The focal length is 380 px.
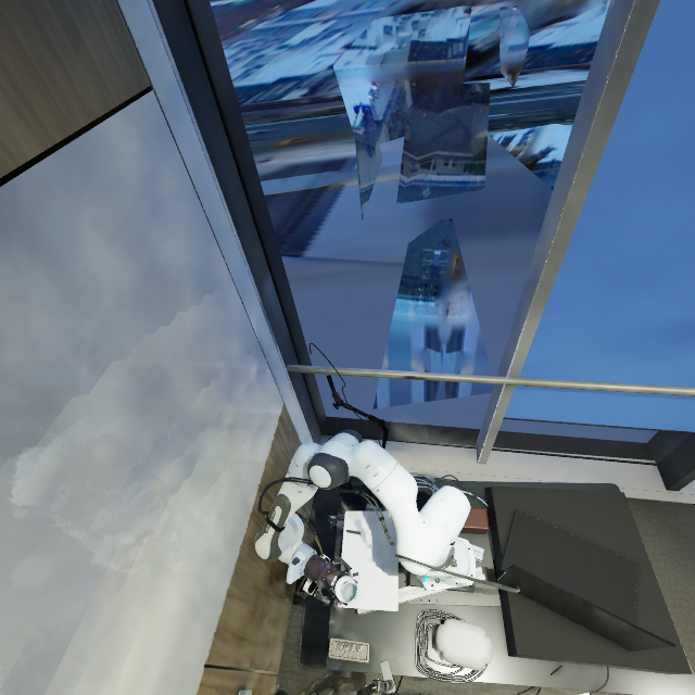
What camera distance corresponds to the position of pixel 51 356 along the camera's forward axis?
61.3cm

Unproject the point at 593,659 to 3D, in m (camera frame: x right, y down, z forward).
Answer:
(0.671, 0.852, 1.030)

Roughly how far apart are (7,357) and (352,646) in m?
1.229

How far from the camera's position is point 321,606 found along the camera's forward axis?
194.7 cm

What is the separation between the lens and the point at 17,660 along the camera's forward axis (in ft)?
1.896

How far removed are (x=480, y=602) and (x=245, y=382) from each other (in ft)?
3.493

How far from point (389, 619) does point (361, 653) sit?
0.130 metres

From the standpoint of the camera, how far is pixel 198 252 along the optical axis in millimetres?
1009

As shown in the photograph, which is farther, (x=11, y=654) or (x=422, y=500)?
(x=422, y=500)

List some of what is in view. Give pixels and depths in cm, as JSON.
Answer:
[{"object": "black box", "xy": [570, 507], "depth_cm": 128.3}, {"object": "round metal can", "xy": [344, 582], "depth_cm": 122.1}, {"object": "rectangular block", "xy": [336, 645], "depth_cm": 118.8}]

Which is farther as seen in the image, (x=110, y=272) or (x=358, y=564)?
(x=358, y=564)

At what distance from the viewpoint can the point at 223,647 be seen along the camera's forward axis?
1.234 metres

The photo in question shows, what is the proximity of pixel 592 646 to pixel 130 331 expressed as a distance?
4.740 ft

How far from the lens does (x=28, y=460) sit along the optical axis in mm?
583

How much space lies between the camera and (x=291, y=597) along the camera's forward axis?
1.955m

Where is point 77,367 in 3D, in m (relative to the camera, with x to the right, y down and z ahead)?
(-0.472, 0.035, 0.661)

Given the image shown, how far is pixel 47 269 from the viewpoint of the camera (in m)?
0.600

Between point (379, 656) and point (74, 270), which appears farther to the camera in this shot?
point (379, 656)
